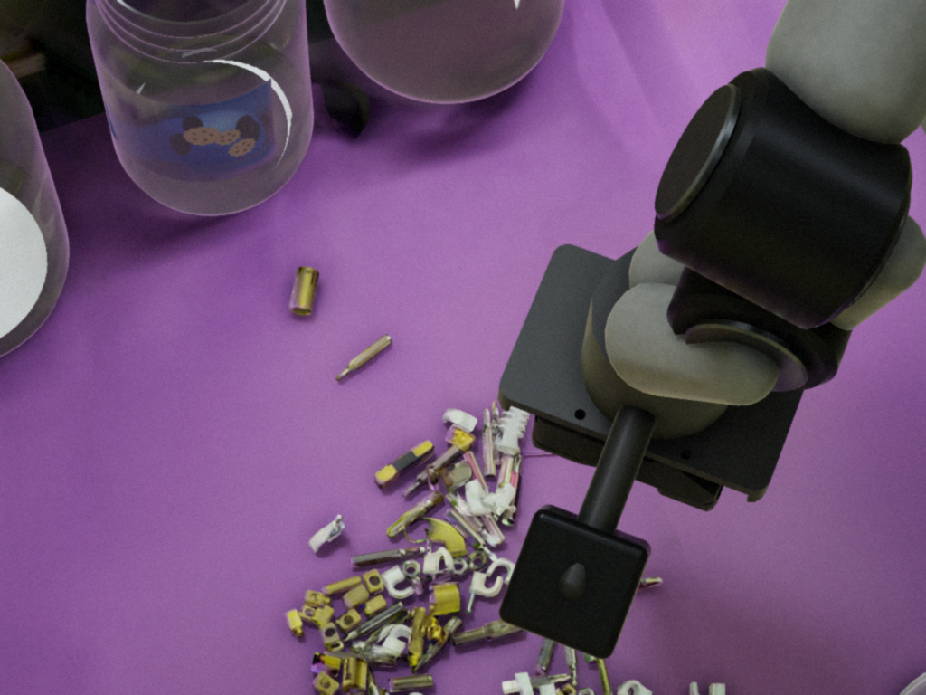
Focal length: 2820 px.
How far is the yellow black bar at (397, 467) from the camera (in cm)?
116.8
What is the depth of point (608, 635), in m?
0.96
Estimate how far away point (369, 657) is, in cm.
113.6
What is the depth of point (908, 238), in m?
0.86
